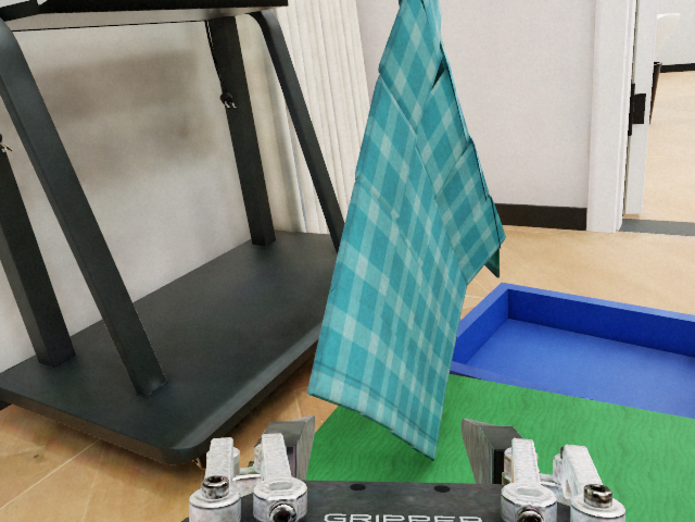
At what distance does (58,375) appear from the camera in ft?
2.793

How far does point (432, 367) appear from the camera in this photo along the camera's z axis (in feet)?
1.803

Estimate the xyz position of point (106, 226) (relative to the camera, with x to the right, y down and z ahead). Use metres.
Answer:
(-0.461, -0.066, 1.080)

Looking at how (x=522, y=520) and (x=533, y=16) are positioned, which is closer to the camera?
(x=522, y=520)

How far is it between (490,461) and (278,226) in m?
1.248

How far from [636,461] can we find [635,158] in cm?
104.3

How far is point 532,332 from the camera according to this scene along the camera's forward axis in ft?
3.128

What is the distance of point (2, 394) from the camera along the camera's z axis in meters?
0.845

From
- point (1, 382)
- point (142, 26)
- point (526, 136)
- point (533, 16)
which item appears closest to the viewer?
point (1, 382)

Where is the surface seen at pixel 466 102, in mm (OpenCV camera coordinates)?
(308, -409, 1430)

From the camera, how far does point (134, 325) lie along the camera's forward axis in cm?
76.2

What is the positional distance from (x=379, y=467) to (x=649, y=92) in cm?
117.6

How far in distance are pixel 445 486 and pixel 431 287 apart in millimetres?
394

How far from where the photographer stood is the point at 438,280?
538mm

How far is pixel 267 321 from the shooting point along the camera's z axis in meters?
0.930

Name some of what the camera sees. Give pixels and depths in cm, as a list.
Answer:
- black stand (264, 326): 91.3 cm

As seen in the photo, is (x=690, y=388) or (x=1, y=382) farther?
(x=1, y=382)

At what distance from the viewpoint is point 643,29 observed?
1.264 meters
